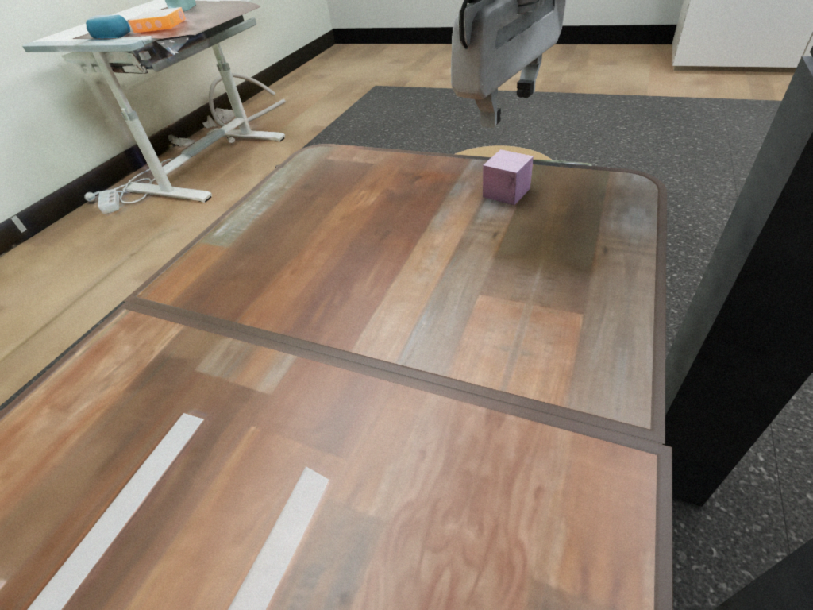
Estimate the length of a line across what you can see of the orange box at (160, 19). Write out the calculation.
Actual size ~ 20.0 cm
Edge pixels: (129, 23), (184, 16)
Size in pixels = sqrt((184 - 129)**2 + (23 - 16)**2) = 55 px
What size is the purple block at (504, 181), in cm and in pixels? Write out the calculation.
Actual size ~ 6.9 cm
Edge pixels: (501, 201), (511, 151)
Size in pixels = sqrt((511 - 501)**2 + (201 - 151)**2) = 51 px
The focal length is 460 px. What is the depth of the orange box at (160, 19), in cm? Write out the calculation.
Depth = focal length * actual size / size in pixels = 460 * 20.0 / 55 = 167.3 cm
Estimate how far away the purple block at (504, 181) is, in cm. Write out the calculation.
Depth = focal length * actual size / size in pixels = 460 * 6.9 / 51 = 62.2 cm
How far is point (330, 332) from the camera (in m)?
0.49
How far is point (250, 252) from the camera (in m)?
0.61
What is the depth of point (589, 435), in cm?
37.3
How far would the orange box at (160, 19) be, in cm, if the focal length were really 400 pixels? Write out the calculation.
Depth = focal length * actual size / size in pixels = 400 * 20.0 / 55 = 145.5 cm
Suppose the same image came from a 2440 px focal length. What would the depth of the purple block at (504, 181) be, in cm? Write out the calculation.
Depth = focal length * actual size / size in pixels = 2440 * 6.9 / 51 = 330.1 cm
